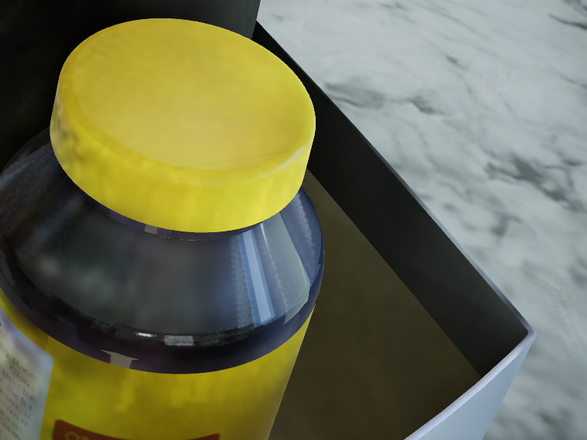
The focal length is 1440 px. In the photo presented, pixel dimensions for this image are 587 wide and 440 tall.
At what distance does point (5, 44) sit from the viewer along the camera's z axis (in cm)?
34.4

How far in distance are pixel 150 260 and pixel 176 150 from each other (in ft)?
0.082

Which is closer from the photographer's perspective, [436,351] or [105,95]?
[105,95]

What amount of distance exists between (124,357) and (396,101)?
0.315m

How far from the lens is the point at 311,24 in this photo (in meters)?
0.624

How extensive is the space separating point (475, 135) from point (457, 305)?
242 mm

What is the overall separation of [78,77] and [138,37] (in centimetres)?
2.1

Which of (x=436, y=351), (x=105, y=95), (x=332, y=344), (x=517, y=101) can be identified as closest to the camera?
(x=105, y=95)

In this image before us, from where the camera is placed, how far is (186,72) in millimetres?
307

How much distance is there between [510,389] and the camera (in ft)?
1.610

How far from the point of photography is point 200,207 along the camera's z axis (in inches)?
11.38

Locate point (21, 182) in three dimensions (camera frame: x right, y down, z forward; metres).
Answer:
(-0.059, -0.008, 0.314)

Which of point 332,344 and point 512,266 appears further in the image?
point 512,266

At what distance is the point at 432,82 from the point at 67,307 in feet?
1.110

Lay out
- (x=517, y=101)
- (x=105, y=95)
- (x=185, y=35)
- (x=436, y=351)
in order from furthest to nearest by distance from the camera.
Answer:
(x=517, y=101) → (x=436, y=351) → (x=185, y=35) → (x=105, y=95)

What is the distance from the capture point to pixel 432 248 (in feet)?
1.190

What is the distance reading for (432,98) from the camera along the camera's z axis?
604 millimetres

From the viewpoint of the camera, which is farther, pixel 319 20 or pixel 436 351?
pixel 319 20

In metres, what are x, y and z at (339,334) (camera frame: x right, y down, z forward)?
(0.013, 0.032, 0.403)

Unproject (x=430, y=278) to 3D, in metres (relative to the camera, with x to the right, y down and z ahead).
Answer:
(0.035, 0.015, 0.366)

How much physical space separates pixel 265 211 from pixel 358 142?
8.5 centimetres

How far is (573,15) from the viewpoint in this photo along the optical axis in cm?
68.0

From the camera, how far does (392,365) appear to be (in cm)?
38.6
